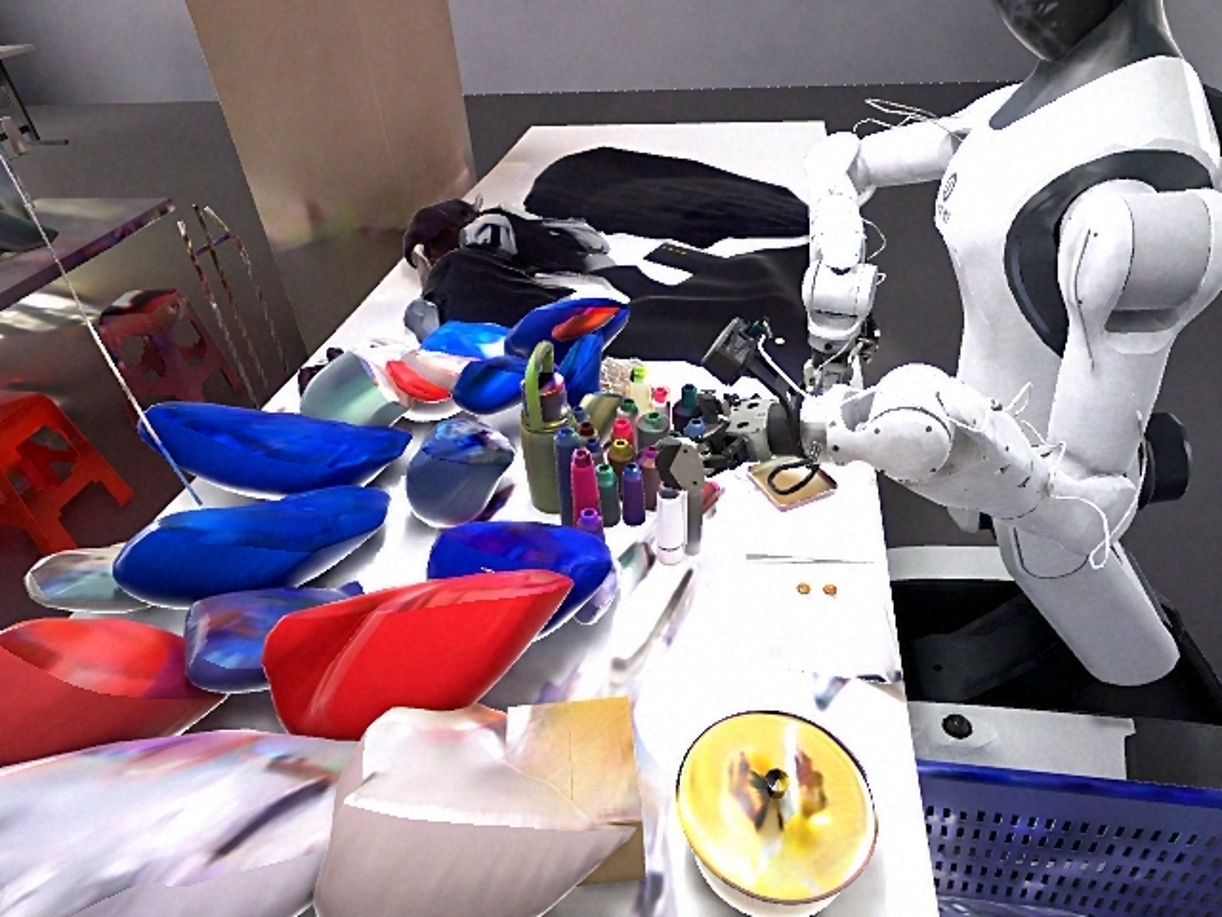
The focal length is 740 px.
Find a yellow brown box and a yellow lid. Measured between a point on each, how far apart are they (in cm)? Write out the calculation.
Yellow brown box: pixel (545, 747), depth ≈ 75.9 cm
Yellow lid: pixel (779, 803), depth ≈ 72.3 cm
Difference in the image plane ≈ 23.5 cm
Depth difference = 75.9 − 72.3 = 3.6 cm
Distance = √(difference in the image plane² + depth difference²) = √(23.5² + 3.6²) = 23.8 cm
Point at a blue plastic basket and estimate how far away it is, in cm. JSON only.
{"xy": [970, 789], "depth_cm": 117.7}
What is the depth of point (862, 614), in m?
1.027
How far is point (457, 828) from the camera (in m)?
0.656
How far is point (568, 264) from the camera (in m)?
1.920
